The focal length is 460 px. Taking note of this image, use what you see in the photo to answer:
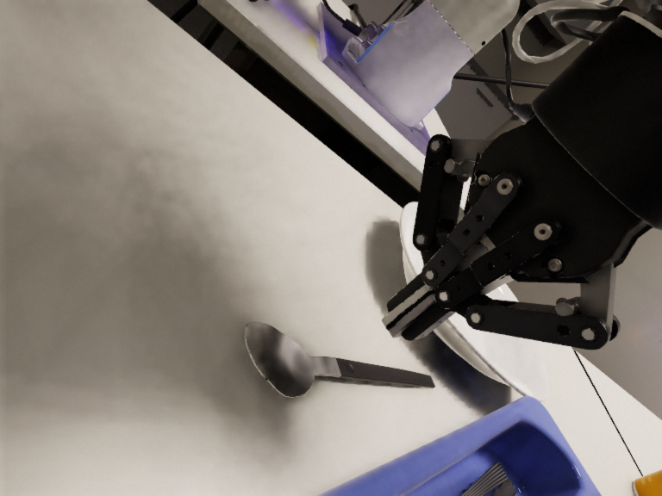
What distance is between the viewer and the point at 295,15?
0.712m

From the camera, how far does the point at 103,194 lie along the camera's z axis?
0.784 feet

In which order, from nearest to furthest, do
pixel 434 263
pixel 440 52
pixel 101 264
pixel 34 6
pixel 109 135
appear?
pixel 101 264 < pixel 434 263 < pixel 109 135 < pixel 34 6 < pixel 440 52

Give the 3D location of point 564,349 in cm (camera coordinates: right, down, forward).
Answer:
(35.8, 15.6, 71.4)

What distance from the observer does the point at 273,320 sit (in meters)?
0.272

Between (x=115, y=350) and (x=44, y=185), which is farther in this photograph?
(x=44, y=185)

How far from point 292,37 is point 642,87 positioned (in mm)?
539

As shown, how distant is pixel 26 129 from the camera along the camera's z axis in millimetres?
229

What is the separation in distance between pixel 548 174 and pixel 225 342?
0.170 m

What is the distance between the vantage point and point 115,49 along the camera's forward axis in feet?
1.088

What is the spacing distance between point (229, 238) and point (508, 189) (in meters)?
0.168

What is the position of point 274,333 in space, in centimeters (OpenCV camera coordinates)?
(-3.1, 4.8, 25.8)

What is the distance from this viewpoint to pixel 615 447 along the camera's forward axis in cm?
59.3

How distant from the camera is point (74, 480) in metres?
0.152

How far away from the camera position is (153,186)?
0.270 m

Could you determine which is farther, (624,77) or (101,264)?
(101,264)

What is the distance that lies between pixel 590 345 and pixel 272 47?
0.497 metres
